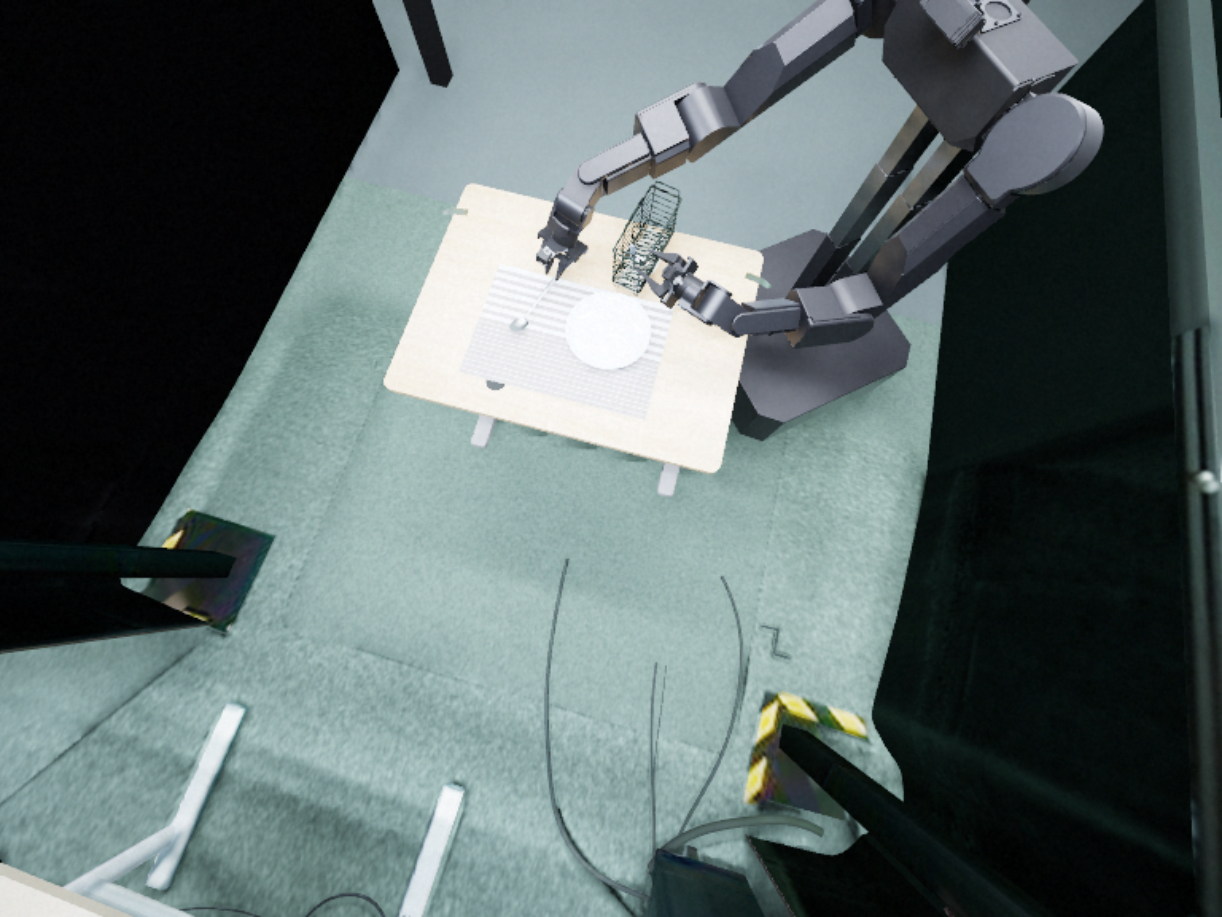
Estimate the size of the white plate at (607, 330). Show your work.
Actual size ≈ 20.1 cm
Edge pixels: (566, 330), (650, 330)
Size in the image = 650 - 566 = 84 px
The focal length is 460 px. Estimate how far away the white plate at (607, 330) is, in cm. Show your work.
Depth = focal length × actual size / size in the image = 460 × 20.1 / 84 = 110.1 cm
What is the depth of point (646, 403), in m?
1.061
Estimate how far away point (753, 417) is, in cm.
154.1
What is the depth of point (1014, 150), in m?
0.683
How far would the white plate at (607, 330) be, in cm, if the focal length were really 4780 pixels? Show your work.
Depth = focal length × actual size / size in the image = 4780 × 20.1 / 84 = 1143.8 cm
